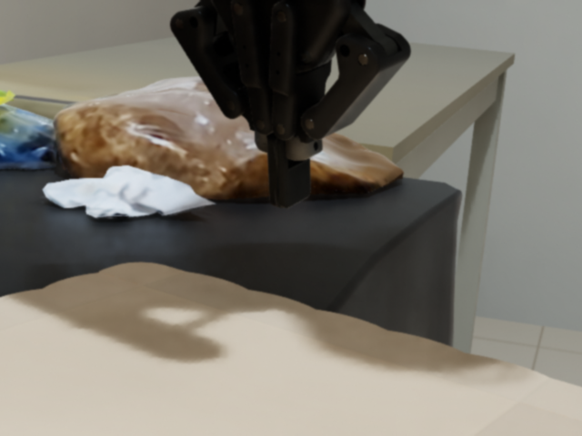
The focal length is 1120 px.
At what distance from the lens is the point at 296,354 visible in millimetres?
510

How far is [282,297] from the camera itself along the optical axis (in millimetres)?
589

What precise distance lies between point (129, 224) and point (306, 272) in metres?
0.138

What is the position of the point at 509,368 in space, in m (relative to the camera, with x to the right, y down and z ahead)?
(0.101, 0.069, 0.515)

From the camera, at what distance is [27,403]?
434 millimetres

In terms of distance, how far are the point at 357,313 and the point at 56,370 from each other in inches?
9.06

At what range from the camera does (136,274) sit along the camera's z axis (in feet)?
1.991

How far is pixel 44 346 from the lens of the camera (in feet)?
1.621

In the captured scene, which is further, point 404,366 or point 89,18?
point 89,18

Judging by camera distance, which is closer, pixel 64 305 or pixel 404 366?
pixel 404 366

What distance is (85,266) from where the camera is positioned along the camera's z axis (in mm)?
631

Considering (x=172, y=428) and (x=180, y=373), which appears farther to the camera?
(x=180, y=373)

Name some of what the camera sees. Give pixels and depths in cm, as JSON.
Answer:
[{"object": "white crumpled tissue", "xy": [122, 196], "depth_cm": 75.0}]

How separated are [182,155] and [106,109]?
0.070 m

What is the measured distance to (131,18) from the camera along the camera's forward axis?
1811 mm

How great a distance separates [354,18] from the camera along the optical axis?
494mm

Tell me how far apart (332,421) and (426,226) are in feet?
1.296

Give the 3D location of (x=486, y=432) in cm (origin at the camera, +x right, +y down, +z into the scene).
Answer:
(7.7, 8.5, 44.4)
